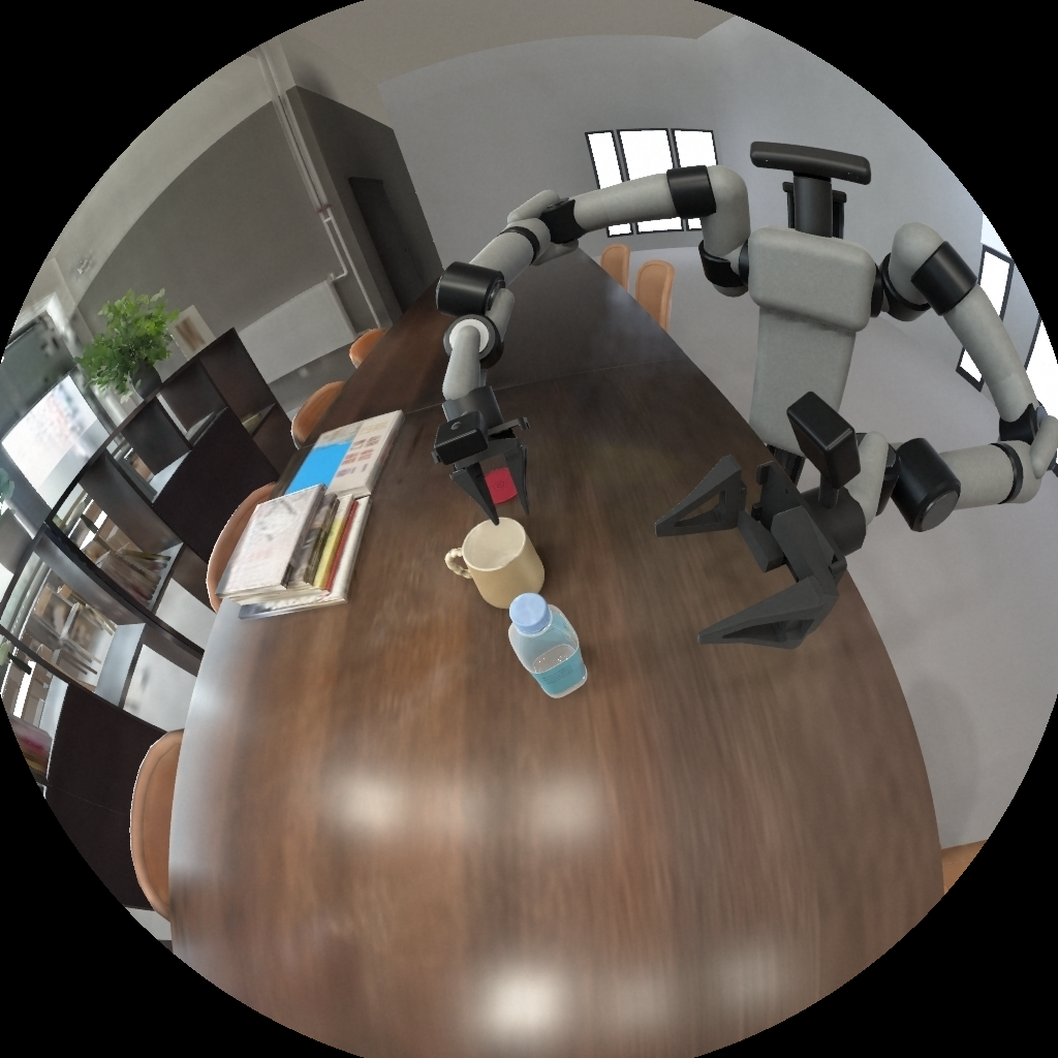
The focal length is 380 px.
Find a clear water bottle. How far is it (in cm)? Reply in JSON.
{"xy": [548, 664], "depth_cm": 31.3}
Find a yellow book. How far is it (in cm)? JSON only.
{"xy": [327, 559], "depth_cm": 59.3}
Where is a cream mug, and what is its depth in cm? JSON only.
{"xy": [508, 554], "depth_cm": 54.3}
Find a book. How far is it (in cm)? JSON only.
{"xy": [272, 536], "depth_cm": 61.5}
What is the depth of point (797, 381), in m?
0.501
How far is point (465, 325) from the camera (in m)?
0.337
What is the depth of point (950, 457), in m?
0.180
